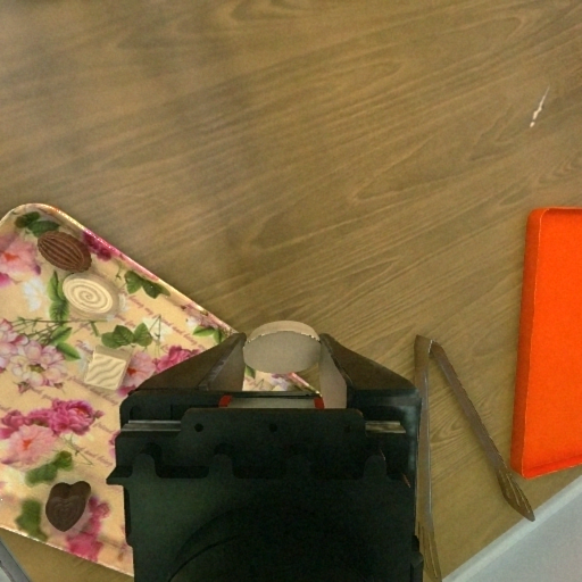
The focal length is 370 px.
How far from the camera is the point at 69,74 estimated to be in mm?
268

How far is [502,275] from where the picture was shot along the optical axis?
0.419 metres

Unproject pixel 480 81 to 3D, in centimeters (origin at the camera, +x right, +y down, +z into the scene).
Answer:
(19.1, -21.2, 37.7)

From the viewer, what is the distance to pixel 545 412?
46.8 cm

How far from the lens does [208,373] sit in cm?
13.2

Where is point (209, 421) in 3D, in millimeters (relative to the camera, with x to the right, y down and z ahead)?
(-22, 35, 101)

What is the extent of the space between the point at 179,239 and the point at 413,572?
0.863 ft

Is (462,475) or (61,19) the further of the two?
(462,475)

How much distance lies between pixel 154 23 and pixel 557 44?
41.3 cm

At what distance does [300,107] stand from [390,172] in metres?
0.104

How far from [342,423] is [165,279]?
0.789 feet

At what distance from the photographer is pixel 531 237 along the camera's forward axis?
414 millimetres

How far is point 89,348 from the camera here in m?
0.290

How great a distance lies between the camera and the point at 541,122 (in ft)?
1.338

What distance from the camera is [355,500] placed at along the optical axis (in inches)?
3.82

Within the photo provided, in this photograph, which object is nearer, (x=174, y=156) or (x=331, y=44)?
(x=174, y=156)
